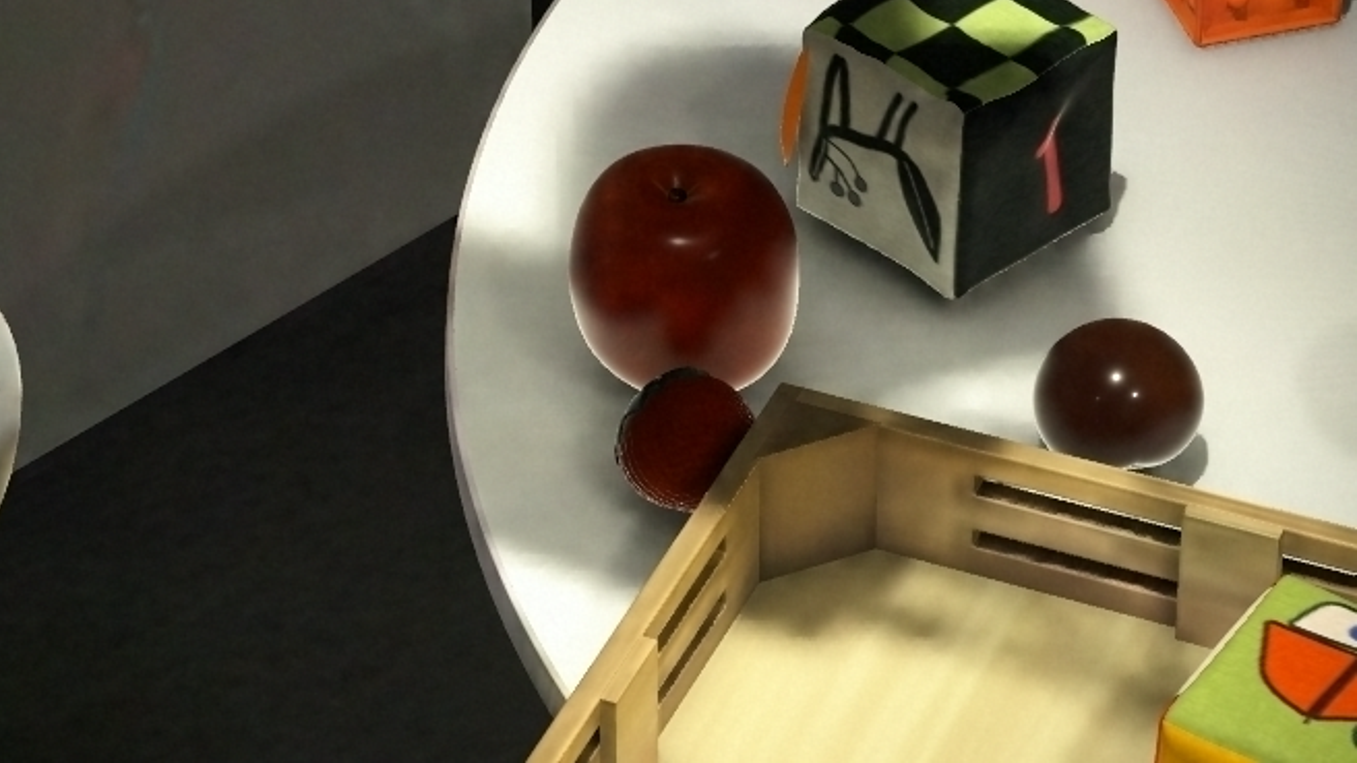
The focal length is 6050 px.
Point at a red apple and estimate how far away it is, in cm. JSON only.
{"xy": [654, 288], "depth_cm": 190.3}
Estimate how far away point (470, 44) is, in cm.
320.3
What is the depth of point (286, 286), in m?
3.180
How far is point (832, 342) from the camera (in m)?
1.976
